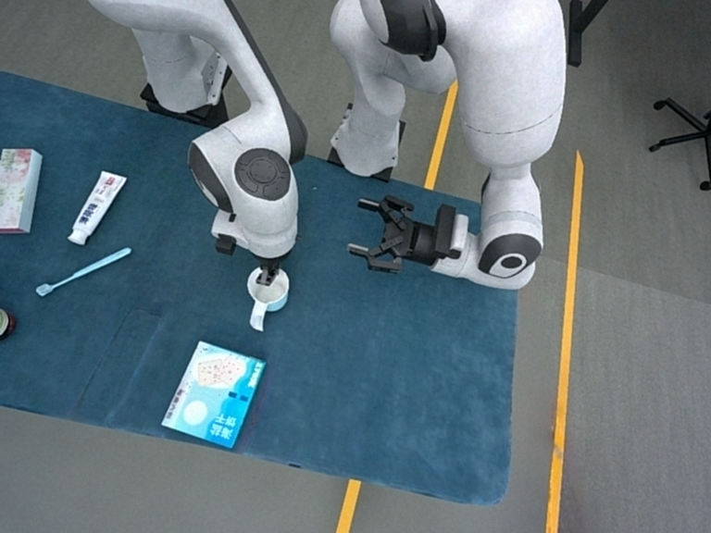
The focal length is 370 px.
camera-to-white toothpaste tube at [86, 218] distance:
804 millimetres
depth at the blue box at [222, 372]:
732 millimetres
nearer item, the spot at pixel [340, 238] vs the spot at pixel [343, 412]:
the spot at pixel [343, 412]
